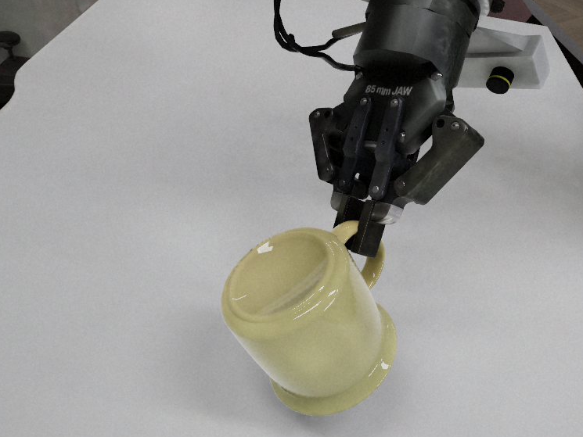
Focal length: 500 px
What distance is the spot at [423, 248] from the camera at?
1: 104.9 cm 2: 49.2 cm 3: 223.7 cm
2
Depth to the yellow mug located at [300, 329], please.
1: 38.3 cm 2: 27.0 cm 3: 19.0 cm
2
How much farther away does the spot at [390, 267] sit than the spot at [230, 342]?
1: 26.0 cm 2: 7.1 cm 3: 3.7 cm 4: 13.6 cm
2
